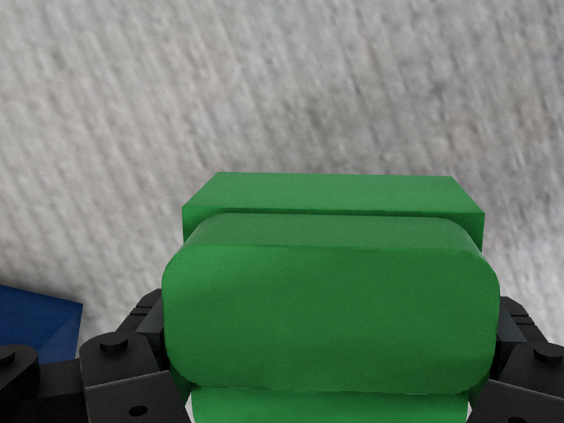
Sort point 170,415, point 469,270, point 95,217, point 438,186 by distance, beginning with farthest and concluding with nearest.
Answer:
point 95,217 > point 438,186 > point 469,270 > point 170,415

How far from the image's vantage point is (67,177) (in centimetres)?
20.7

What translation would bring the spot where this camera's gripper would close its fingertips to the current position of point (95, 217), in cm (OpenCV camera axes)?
(-7.7, -2.3, 5.9)

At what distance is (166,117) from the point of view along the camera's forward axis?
19.9 cm

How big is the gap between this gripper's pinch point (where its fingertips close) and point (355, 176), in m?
0.035

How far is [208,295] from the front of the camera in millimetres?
107

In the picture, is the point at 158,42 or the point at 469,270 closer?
the point at 469,270

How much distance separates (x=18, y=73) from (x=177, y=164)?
0.059m

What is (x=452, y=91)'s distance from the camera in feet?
0.621

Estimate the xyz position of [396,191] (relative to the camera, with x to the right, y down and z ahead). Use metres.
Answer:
(0.027, -0.005, 0.137)

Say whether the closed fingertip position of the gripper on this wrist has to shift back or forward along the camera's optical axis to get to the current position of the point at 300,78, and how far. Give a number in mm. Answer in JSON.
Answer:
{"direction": "forward", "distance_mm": 41}

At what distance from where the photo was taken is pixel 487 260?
20.3 centimetres

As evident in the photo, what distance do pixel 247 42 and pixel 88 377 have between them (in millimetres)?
124

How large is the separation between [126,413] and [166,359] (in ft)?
0.122

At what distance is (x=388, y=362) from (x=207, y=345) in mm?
33

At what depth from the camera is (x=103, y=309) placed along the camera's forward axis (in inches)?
8.62

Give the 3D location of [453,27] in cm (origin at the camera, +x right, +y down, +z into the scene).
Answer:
(5.4, -5.8, 18.4)

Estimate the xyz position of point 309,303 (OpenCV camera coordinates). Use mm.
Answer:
(5, 16, 106)

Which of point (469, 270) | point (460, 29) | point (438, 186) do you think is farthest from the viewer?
point (460, 29)

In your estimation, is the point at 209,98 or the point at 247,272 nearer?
the point at 247,272

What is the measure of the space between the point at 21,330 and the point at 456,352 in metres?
0.145

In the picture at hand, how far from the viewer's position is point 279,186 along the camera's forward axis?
14.3 cm

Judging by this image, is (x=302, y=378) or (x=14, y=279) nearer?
(x=302, y=378)

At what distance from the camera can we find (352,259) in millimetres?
103

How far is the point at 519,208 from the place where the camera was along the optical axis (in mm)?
197

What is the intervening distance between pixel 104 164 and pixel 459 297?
0.461ft

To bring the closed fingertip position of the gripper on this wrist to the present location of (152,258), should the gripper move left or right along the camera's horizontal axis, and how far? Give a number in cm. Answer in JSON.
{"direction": "left", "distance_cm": 5.8}
